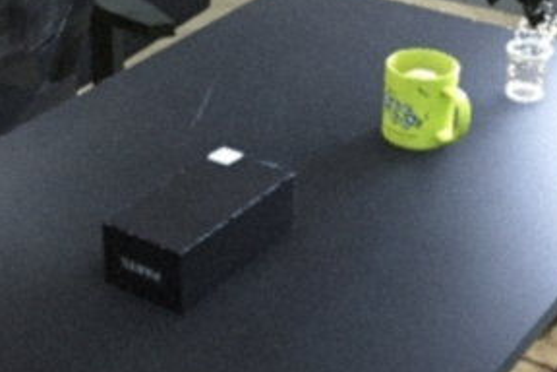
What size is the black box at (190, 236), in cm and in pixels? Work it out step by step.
Real size ~ 22.3 cm
Opposite edges: (114, 285), (291, 172)
Size in the image = sqrt((291 - 114)**2 + (285 - 172)**2) = 210 px
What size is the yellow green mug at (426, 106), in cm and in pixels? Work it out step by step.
Real size ~ 12.4 cm
Opposite edges: (426, 50), (426, 148)
Size in the image = 148 - 50 = 98 px
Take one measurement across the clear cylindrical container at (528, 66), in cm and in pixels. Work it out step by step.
Real size ~ 8.3 cm
Opposite edges: (528, 39), (528, 100)
Size in the image = 100 - 39 = 61 px
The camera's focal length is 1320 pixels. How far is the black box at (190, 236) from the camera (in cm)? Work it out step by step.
Depth = focal length * real size / size in the image = 1320 * 22.3 / 210 = 140.2 cm
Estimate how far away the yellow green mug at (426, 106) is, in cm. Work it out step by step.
Depth = focal length * real size / size in the image = 1320 * 12.4 / 98 = 167.0 cm
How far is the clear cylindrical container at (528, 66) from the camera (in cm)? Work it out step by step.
Depth = focal length * real size / size in the image = 1320 * 8.3 / 61 = 179.6 cm
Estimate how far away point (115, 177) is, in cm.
153.0
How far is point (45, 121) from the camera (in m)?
1.654
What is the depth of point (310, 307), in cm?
130.6
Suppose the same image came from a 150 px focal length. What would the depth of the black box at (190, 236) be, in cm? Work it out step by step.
Depth = focal length * real size / size in the image = 150 * 22.3 / 210 = 15.9 cm
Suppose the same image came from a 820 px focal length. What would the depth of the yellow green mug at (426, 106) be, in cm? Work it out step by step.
Depth = focal length * real size / size in the image = 820 * 12.4 / 98 = 103.8 cm
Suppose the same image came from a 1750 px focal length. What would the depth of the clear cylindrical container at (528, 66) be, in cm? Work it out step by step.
Depth = focal length * real size / size in the image = 1750 * 8.3 / 61 = 238.1 cm
